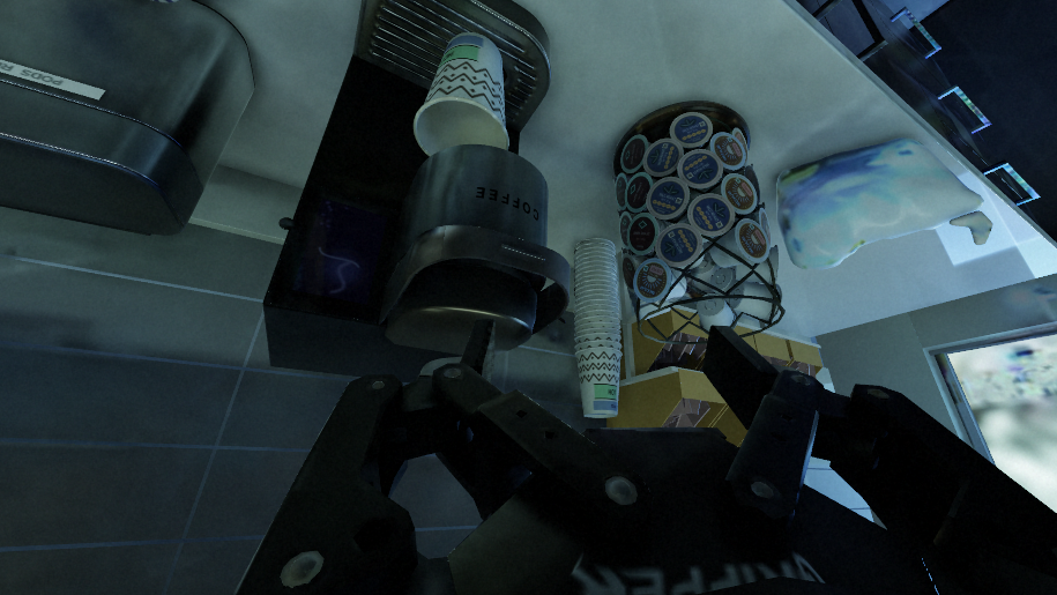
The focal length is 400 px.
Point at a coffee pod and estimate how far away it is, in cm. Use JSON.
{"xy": [694, 175], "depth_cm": 45.8}
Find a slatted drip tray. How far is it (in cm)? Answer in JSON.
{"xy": [403, 14], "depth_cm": 38.2}
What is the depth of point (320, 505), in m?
0.068
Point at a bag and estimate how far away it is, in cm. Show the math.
Position in the image: (901, 198)
Edges: (872, 145), (887, 239)
Span in the image = √((887 − 872)² + (239 − 145)²) = 95 px
Actual span ≈ 13.6 cm
Depth = focal length × actual span ÷ span in the image = 400 × 13.6 ÷ 95 = 57.3 cm
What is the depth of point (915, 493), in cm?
9.2
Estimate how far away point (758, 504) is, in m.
0.068
